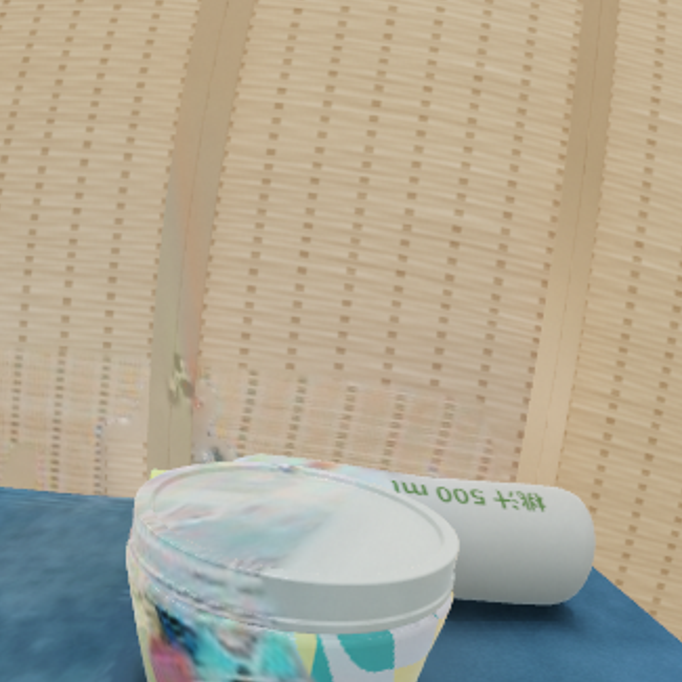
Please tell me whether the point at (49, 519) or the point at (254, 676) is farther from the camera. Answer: the point at (49, 519)
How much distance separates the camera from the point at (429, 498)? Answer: about 11.2 inches
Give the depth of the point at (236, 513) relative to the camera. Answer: about 7.6 inches
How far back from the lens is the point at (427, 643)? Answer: about 6.8 inches
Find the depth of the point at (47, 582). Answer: about 10.1 inches
